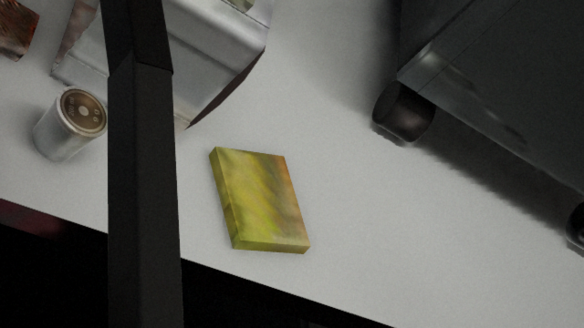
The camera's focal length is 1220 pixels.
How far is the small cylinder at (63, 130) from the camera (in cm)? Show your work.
Real span ≈ 6.1 cm
Opposite edges: (40, 154), (97, 97)
Span in pixels = √((97 - 40)² + (154 - 97)²) = 81 px
Depth = focal length × real span / span in pixels = 1220 × 6.1 / 81 = 91.9 cm
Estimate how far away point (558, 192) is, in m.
1.34
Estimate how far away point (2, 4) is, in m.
0.97
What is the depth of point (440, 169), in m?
1.23
